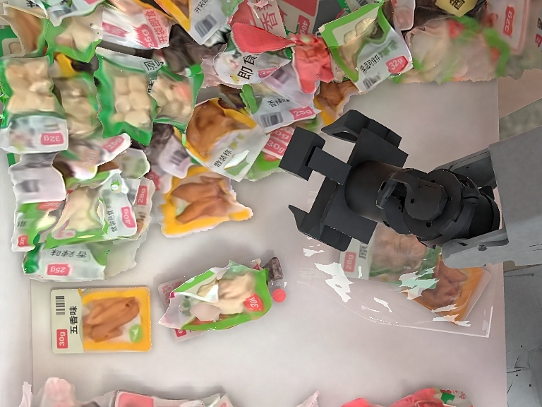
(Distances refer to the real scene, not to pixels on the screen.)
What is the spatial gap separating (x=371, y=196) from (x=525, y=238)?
0.512 ft

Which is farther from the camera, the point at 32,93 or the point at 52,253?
the point at 52,253

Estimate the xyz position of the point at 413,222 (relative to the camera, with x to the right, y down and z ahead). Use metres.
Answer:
(0.123, 0.017, 0.679)

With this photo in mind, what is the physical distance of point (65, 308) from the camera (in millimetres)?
1006

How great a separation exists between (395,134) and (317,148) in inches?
4.99

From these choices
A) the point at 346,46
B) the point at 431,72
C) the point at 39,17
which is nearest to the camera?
the point at 39,17

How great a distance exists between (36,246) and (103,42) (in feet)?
0.891

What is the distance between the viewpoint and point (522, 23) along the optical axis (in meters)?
0.976

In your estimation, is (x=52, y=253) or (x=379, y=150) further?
(x=52, y=253)

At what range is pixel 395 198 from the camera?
0.723 meters

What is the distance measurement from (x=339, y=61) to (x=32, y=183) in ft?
1.291

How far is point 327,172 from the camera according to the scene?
0.737m

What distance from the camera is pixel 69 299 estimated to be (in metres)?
1.005

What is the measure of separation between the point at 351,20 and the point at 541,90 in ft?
1.625

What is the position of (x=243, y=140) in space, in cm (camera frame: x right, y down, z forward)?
(-3.4, -7.7, 97.0)

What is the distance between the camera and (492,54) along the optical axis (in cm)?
98.3

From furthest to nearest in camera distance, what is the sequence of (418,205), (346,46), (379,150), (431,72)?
(431,72) → (346,46) → (379,150) → (418,205)

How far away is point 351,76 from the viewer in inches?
36.07

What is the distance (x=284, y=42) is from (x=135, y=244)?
1.025 ft

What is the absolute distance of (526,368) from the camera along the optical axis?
1483 mm

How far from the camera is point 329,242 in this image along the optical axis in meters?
0.807

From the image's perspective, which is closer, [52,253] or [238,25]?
[238,25]

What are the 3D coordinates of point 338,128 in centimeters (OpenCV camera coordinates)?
(7.0, -7.8, 81.3)
